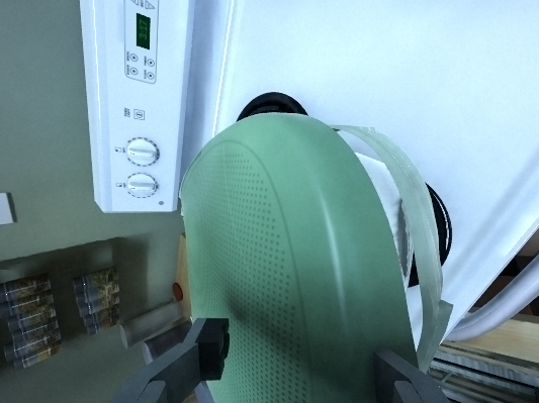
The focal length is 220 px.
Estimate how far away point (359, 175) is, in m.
0.092
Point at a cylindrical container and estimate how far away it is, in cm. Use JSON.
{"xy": [143, 330], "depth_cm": 76.9}
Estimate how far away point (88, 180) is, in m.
0.531
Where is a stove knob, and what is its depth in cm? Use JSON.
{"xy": [143, 146], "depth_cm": 42.5}
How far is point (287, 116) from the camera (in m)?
0.100
